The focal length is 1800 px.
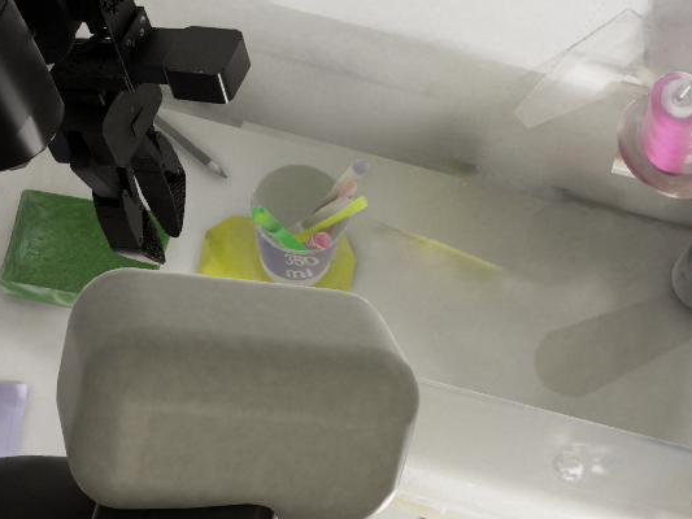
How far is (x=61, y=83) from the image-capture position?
1.264 meters

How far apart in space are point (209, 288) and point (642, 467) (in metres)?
0.595

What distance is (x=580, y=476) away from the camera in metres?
1.320

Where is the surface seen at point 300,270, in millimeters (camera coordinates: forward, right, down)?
(1540, -39, 9)

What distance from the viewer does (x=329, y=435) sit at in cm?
78.7

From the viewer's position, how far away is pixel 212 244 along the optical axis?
1601mm

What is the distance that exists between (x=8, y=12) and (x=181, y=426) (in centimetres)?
44.8

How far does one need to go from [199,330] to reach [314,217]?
75.2 centimetres

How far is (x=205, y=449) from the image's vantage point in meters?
0.775

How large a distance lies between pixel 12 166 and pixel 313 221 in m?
0.398

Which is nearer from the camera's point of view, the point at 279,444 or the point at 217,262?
the point at 279,444

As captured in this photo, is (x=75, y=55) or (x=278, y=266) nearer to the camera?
(x=75, y=55)

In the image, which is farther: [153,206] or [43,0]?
[153,206]

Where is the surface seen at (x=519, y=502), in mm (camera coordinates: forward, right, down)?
(1319, 127, 178)

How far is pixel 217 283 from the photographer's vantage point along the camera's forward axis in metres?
0.829

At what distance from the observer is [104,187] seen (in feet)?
4.300

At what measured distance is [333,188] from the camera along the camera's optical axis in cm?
151.6

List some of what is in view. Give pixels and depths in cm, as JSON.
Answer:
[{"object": "green marker", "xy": [271, 226], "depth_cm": 151.5}, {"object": "pink thread cone", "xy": [682, 148], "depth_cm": 136.2}, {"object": "blue lidded jar", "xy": [686, 269], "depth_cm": 158.8}]
